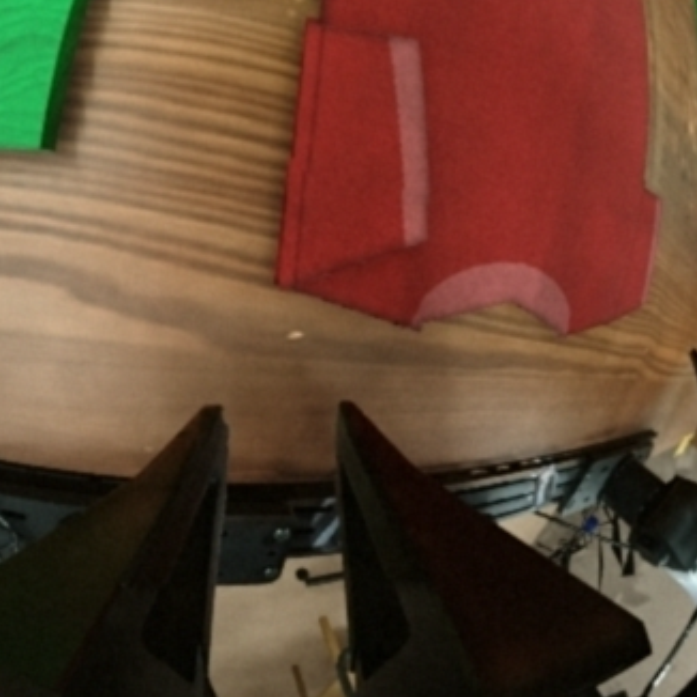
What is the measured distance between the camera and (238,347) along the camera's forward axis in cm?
18.2

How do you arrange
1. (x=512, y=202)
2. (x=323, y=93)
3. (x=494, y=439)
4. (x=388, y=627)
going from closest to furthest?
(x=388, y=627) → (x=323, y=93) → (x=512, y=202) → (x=494, y=439)

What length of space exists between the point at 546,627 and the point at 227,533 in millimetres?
194

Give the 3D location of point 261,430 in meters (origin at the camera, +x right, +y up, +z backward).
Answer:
(-0.045, -0.045, -0.207)

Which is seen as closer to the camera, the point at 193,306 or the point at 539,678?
the point at 539,678

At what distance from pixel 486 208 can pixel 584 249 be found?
104mm

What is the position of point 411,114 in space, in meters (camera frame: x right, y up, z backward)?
(0.033, 0.104, -0.158)

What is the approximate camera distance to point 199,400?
0.186 meters

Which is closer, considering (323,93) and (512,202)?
(323,93)

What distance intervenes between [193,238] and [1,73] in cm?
10.9

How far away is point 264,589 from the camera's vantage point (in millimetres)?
1501

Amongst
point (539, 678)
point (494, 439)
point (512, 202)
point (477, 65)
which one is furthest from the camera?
point (494, 439)

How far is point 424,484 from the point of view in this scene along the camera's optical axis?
0.059 metres

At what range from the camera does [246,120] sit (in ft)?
0.466

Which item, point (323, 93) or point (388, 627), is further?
point (323, 93)

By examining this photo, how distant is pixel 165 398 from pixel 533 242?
226 millimetres

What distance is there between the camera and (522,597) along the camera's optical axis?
34 millimetres

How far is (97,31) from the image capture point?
10.0 centimetres

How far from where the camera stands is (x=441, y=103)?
0.165m

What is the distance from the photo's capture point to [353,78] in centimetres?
14.2

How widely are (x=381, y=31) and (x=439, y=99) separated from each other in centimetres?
4.3

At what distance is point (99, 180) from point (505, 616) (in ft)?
0.584

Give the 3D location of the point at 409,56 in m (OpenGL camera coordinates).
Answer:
(0.034, 0.130, -0.146)
